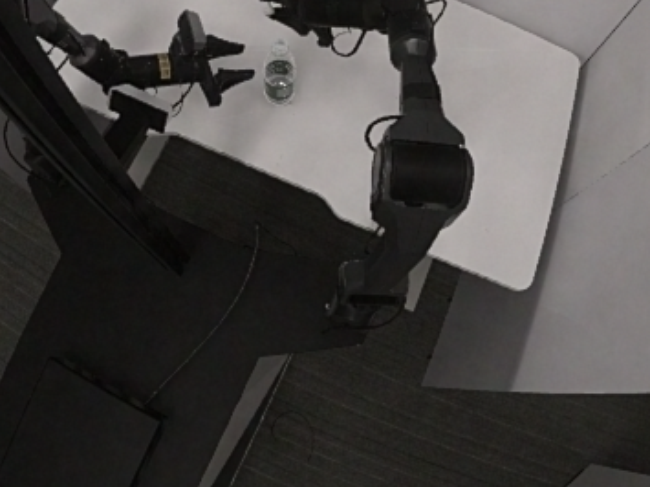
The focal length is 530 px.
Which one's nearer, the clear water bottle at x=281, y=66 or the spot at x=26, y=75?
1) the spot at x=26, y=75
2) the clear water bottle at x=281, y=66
1
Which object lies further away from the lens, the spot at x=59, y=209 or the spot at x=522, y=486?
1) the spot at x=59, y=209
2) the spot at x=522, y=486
2
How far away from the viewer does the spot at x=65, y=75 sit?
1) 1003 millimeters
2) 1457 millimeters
1
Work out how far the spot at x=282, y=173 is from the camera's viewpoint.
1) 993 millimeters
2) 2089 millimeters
1
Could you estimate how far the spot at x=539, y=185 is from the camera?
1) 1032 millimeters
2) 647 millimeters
1
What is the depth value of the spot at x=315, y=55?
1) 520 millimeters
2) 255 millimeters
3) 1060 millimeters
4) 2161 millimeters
3
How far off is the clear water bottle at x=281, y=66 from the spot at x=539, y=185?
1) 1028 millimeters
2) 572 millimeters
2
